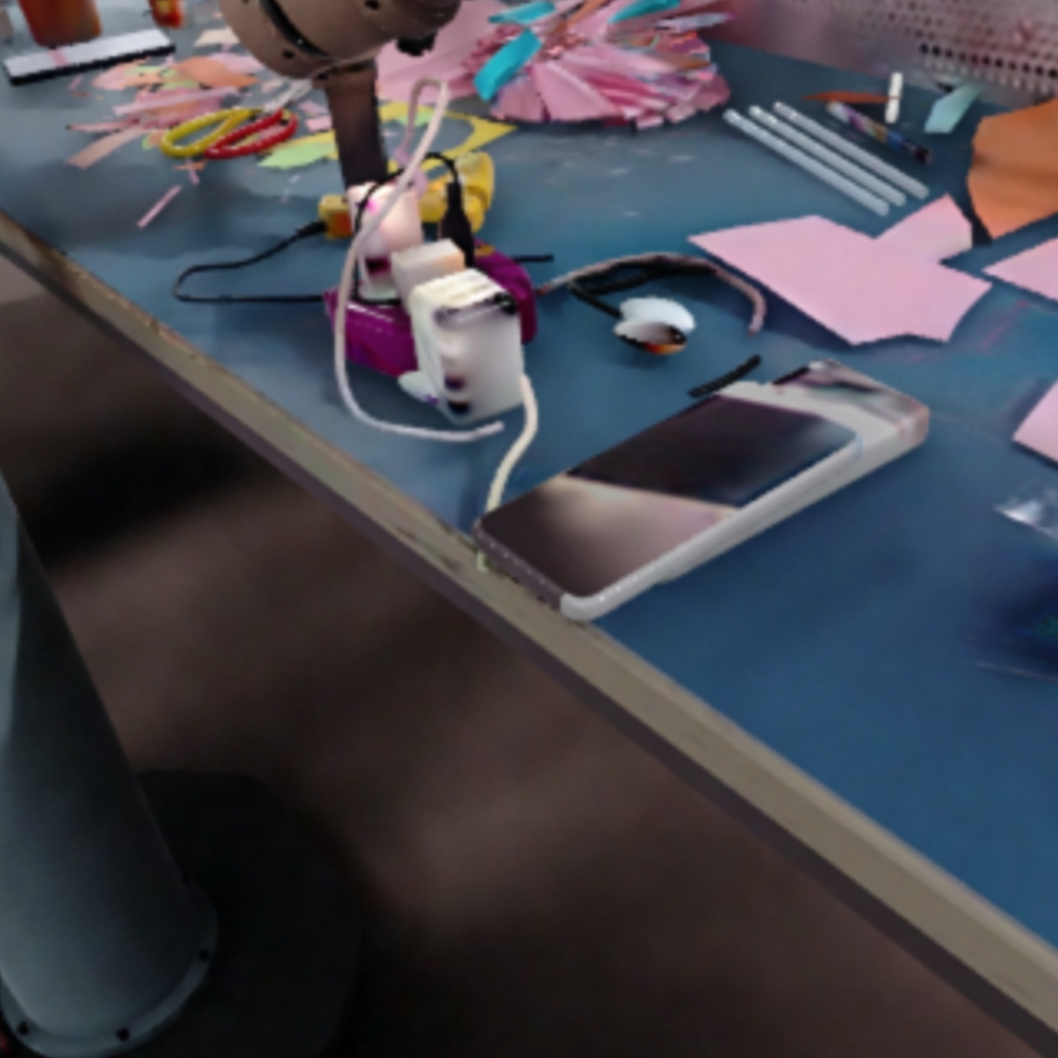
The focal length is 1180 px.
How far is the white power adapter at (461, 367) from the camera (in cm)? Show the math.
True span ~ 7.2 cm
Edge pixels: (461, 271), (461, 423)
Span in the image = 423 - 271 = 152 px
Distance = focal length * true span / span in the image = 1180 * 7.2 / 152 = 55.9 cm
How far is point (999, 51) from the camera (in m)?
0.843
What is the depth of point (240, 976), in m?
1.141
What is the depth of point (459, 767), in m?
1.388
